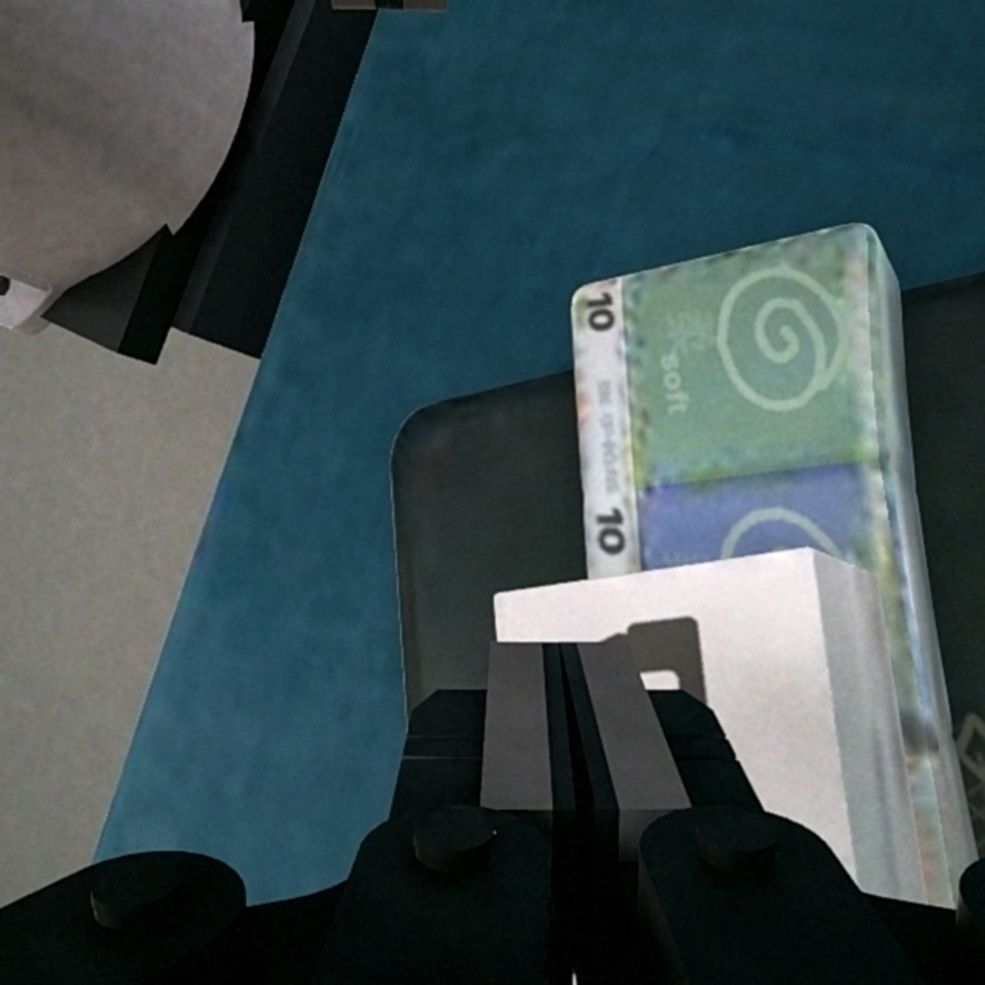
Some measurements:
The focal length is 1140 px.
distance gripper fingertips→pixel (719,497) in centimetres? Answer: 15.0 centimetres
Give the two-axis move, ignoring depth, that centers the gripper on pixel (248,20). Measure in centimetres. Answer: 9.0 centimetres left, then 12.2 centimetres up
I want to touch pixel (938,373). How should I move, in my own frame in centimetres? Answer: 10.0 centimetres right, then 1.8 centimetres up, then 17.2 centimetres forward
How far forward until the jaws are level with pixel (248,20) in centimetres? Answer: 31.8 centimetres
